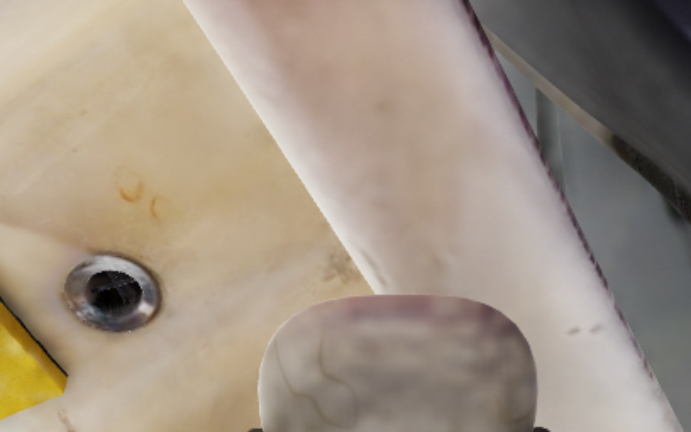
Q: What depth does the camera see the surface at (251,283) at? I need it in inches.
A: 19.1 in
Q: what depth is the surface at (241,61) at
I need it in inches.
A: 4.7 in
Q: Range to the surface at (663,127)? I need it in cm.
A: 21.3 cm
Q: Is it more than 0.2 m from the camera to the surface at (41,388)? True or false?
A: true
